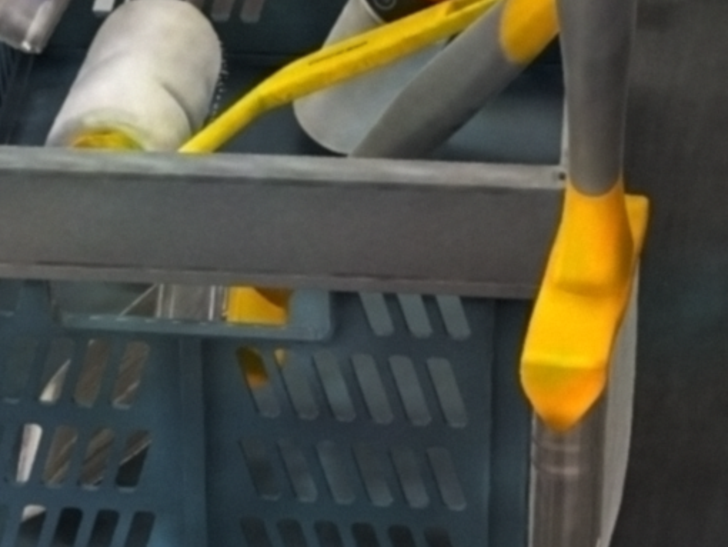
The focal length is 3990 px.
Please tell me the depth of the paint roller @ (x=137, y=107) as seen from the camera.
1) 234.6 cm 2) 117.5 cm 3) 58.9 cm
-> 2
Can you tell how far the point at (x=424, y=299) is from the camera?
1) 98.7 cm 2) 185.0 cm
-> 1
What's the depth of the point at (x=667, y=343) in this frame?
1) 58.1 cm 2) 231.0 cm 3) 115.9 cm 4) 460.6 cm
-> 3
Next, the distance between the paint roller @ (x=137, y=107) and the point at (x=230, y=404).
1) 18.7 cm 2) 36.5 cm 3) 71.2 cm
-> 1
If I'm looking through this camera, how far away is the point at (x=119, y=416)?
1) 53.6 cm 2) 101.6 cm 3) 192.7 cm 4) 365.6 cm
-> 2
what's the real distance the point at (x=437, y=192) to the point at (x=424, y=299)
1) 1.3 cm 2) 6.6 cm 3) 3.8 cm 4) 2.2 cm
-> 3
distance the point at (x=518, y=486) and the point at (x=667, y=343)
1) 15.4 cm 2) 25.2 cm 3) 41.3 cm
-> 1
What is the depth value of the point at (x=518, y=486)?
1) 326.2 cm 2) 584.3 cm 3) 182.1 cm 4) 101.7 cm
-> 4
